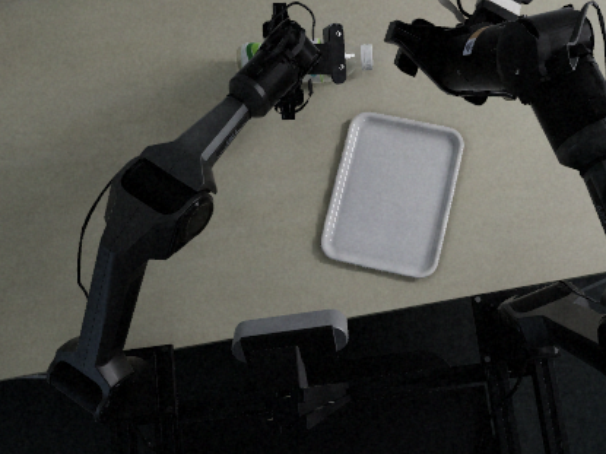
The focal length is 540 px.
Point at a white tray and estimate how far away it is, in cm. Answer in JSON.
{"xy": [409, 175], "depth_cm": 90.5}
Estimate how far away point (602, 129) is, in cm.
40.4
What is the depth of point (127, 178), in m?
0.595
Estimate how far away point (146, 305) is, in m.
0.898
